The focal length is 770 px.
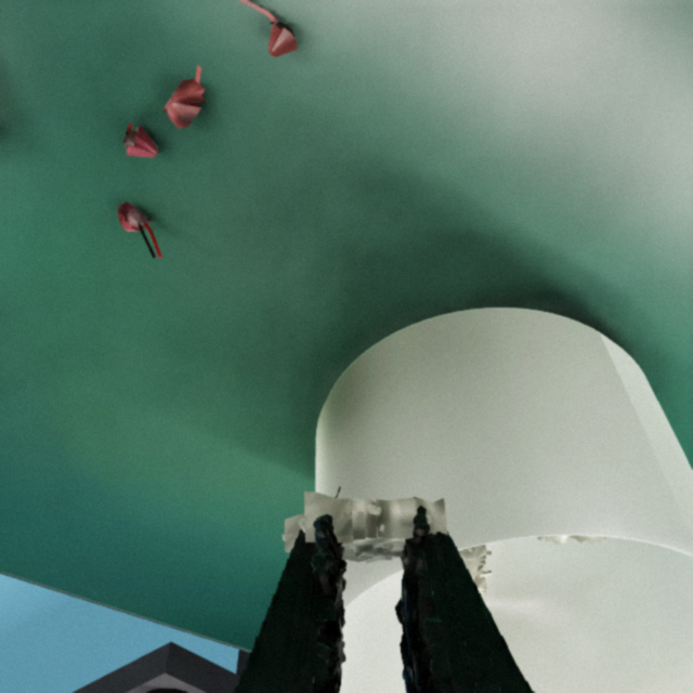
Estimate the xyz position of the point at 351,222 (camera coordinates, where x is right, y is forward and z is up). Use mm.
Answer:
(1, 162, 26)

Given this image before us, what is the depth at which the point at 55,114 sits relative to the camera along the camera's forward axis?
0.15m

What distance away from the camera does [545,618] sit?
18.8 centimetres

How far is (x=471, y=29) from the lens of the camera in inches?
5.36

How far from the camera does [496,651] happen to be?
78 millimetres

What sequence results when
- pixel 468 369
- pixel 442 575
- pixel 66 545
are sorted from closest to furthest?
pixel 442 575 < pixel 468 369 < pixel 66 545

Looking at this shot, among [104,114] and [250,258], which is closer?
[104,114]

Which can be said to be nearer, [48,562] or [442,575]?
[442,575]

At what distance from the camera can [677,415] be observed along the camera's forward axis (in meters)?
0.20

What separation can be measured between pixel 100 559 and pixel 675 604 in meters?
0.17

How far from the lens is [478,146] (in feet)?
0.49

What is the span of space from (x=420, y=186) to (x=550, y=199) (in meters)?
0.03

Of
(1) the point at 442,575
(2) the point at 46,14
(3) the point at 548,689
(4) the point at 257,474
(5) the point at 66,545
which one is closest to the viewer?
(1) the point at 442,575

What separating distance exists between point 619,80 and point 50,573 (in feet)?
0.71

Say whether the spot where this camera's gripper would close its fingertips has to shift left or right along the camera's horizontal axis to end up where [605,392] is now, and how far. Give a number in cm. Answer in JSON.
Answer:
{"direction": "right", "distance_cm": 4.8}

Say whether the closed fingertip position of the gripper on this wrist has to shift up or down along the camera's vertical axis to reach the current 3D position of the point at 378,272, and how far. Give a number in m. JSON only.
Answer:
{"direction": "up", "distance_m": 0.043}

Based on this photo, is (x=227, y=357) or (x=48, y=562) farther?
(x=48, y=562)

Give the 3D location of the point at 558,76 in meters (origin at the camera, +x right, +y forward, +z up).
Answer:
(0.039, 0.141, 0.049)

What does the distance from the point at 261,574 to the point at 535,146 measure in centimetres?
16.2

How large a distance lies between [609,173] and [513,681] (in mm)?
111

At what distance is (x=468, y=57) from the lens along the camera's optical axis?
139mm

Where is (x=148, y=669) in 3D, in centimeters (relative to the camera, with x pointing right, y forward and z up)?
(-7.3, 28.5, -11.9)

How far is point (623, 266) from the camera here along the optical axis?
16.9 cm

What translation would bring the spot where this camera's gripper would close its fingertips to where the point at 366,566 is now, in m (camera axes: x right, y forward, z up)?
(0.000, 0.028, -0.013)

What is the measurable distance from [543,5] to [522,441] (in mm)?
76

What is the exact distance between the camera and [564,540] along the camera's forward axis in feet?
0.55

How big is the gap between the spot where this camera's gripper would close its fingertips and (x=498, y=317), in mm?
74
